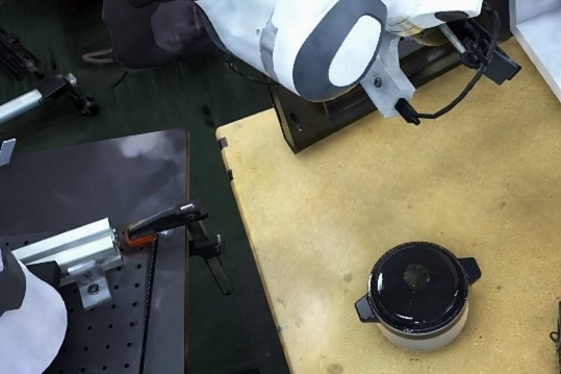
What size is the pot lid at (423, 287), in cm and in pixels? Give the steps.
Physical span ≈ 12.4 cm
Edges: (367, 287), (468, 287)
Span in the image = 468 − 367 = 101 px
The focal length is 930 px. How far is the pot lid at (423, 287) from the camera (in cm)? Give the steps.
Depth = focal length × physical span / span in the image = 930 × 12.4 / 101 = 114.2 cm
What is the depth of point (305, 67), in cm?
82.4
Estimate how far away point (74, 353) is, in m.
1.077
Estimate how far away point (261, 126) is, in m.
1.423
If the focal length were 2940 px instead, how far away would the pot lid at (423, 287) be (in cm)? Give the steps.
Depth = focal length × physical span / span in the image = 2940 × 12.4 / 101 = 361.0 cm
